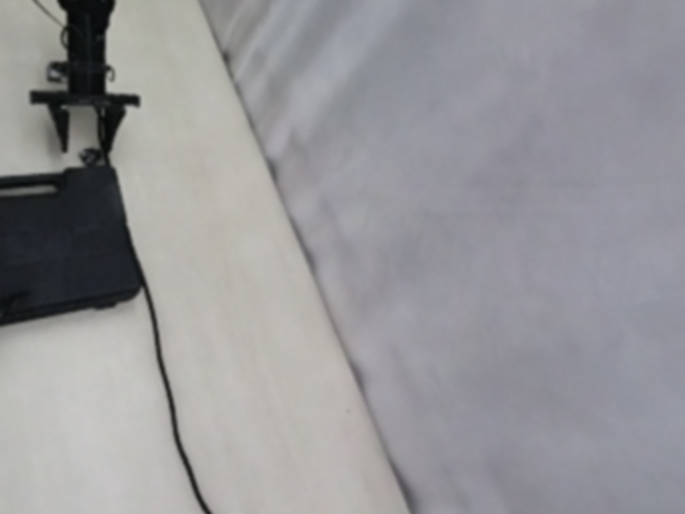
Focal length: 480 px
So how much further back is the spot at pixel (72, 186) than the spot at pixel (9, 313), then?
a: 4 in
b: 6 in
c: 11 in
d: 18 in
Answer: a
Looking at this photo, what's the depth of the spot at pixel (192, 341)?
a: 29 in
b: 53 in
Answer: a
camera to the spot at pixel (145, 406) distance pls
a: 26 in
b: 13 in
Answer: a
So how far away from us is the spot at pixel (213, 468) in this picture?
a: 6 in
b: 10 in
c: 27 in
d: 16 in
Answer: c
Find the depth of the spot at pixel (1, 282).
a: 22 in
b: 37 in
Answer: a
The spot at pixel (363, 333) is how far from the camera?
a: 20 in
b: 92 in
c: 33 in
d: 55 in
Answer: c
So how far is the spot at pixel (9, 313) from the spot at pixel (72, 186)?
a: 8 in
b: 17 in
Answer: a
